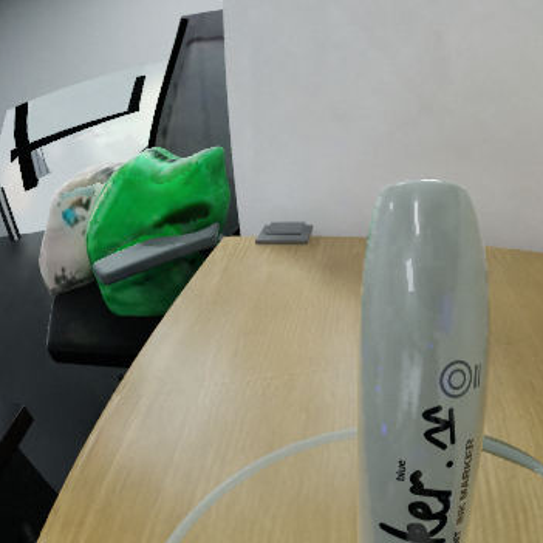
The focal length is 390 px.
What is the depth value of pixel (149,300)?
92 cm.
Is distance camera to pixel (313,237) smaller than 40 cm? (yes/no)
No.
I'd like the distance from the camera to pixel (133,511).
20 cm.
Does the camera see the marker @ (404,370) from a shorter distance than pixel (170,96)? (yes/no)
Yes.
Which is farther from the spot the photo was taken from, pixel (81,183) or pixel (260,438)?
Pixel (81,183).
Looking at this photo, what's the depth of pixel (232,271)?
46 cm.
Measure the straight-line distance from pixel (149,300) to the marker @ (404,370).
93 cm.
